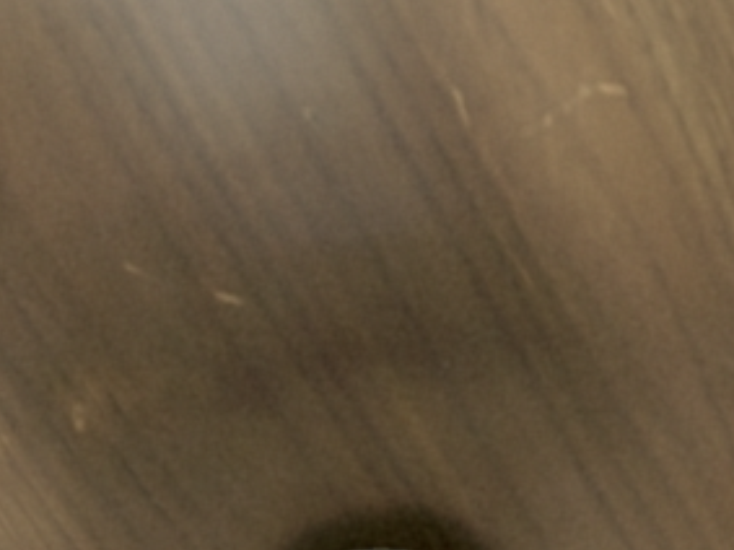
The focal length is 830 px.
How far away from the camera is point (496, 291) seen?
0.145m

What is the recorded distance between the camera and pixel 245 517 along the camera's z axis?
16.0 cm

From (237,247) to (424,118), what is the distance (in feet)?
0.131

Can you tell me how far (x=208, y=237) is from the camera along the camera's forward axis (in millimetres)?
145

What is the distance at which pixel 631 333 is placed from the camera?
0.478ft

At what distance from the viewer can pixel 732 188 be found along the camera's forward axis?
0.450 feet

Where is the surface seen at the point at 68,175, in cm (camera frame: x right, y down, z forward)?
(-5.4, -1.8, 14.3)

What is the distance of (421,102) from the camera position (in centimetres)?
13.6

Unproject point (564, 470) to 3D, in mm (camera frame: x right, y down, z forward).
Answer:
(38, 38, 154)

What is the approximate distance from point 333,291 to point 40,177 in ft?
0.191

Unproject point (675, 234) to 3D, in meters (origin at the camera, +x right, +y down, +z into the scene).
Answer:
(0.055, -0.007, 0.140)

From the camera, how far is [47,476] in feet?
0.528

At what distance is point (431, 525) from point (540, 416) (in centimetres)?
3.2

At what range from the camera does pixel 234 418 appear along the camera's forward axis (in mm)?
154

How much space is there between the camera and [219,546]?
16.3 centimetres
